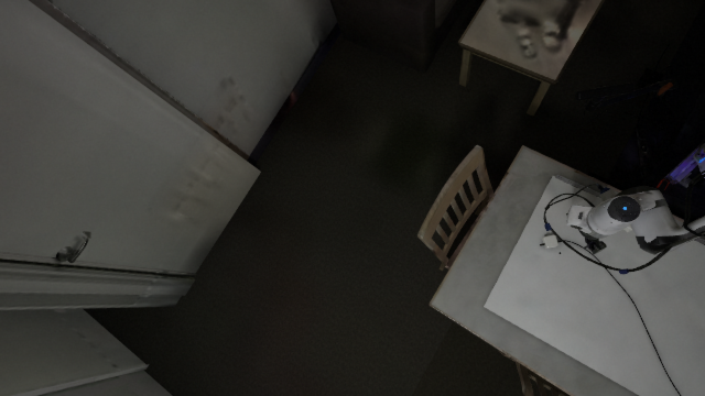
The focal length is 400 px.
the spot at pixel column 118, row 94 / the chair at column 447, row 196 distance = 1.3 m.
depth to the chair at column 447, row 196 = 1.5 m.
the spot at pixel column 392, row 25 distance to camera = 2.3 m.
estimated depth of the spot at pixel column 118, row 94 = 1.5 m.
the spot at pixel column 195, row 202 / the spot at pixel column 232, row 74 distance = 0.7 m.
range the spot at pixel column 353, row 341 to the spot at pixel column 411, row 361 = 0.3 m.
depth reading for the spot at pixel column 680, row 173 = 1.5 m.
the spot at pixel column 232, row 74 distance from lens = 2.1 m.
